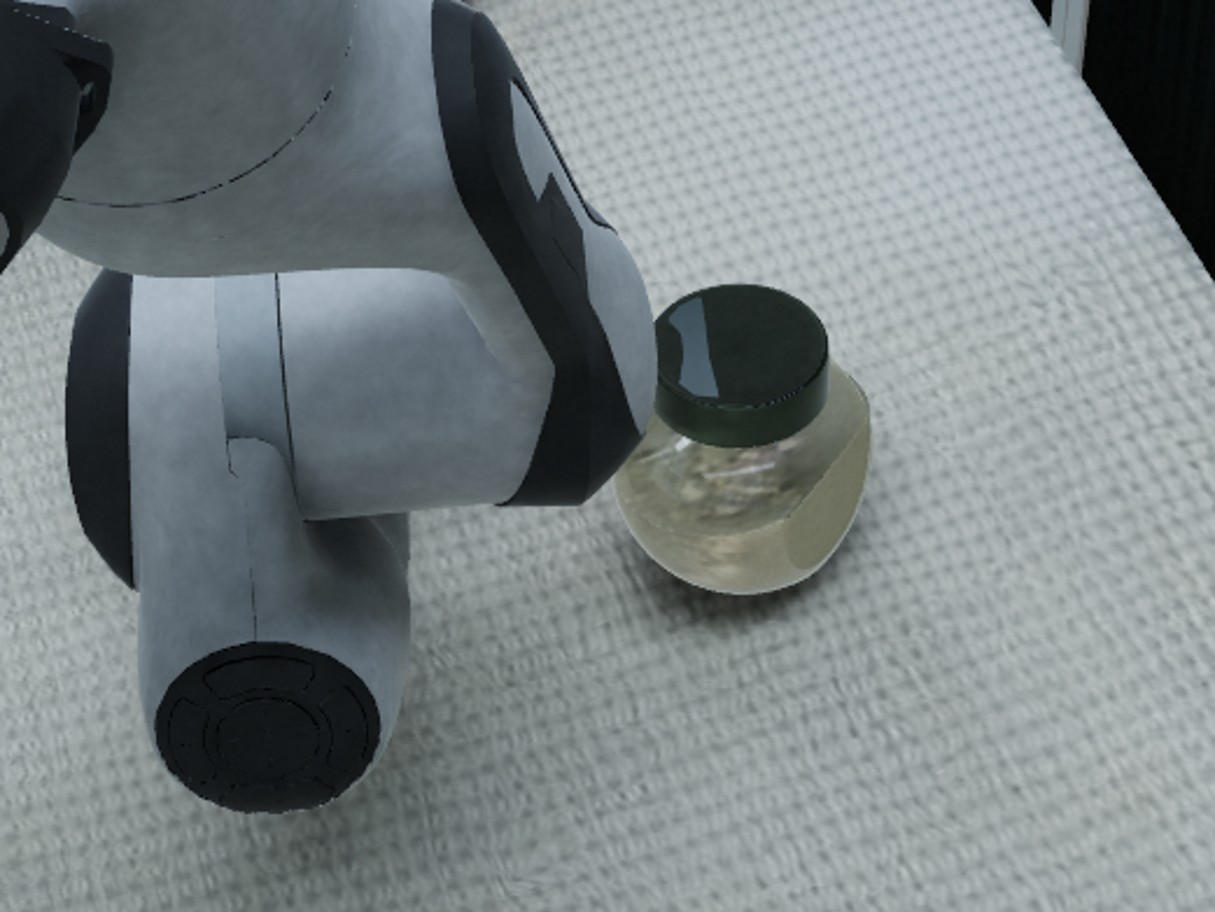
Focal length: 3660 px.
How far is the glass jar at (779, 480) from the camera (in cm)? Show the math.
Real size ≈ 9.3 cm
Edges: (627, 526), (874, 452)
Apparent size = √((874 - 627)² + (526 - 452)²) = 258 px
Distance from the camera = focal length × real size / apparent size = 3660 × 9.3 / 258 = 131.9 cm
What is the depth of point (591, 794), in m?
1.269
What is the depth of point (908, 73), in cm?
153.4
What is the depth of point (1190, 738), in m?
1.269
